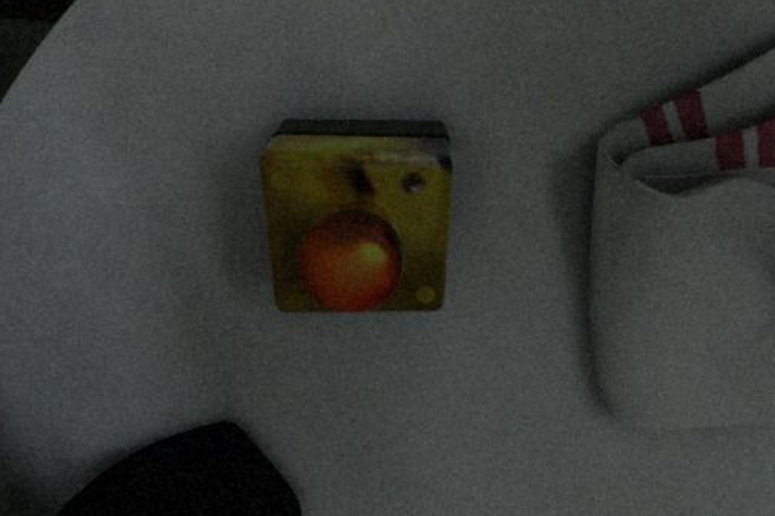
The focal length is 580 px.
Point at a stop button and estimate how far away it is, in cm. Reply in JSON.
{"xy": [357, 232], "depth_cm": 19.5}
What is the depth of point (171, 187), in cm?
27.7
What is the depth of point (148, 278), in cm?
29.8
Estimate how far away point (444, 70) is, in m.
0.25
